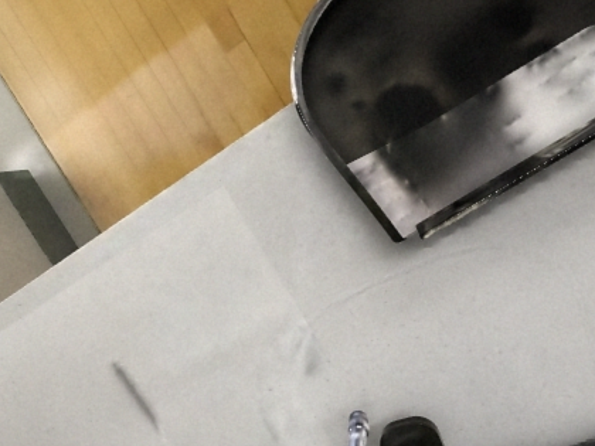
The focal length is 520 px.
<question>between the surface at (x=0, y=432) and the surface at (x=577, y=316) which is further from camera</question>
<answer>The surface at (x=0, y=432).</answer>
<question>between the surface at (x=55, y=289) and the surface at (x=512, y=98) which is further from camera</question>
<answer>The surface at (x=55, y=289).</answer>
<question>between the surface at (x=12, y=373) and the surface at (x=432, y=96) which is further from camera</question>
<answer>The surface at (x=12, y=373).</answer>
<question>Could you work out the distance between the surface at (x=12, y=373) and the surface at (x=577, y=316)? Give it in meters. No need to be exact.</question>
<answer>0.43m.</answer>
